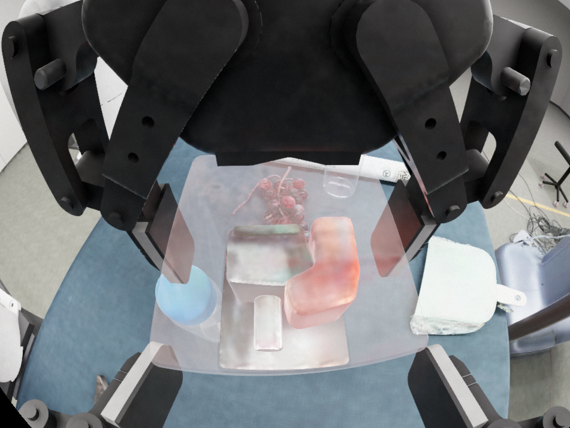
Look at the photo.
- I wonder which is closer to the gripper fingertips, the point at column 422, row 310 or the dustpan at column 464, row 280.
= point at column 422, row 310
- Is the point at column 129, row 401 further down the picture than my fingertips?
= yes
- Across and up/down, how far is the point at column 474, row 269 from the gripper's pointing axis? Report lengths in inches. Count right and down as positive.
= [10.1, 3.6]
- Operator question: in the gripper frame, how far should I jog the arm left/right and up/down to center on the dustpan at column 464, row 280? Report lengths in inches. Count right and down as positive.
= [9.2, 4.0]
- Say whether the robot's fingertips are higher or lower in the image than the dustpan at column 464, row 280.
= lower
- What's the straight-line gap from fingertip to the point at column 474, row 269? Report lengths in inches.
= 13.3
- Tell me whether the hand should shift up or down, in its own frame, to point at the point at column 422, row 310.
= down
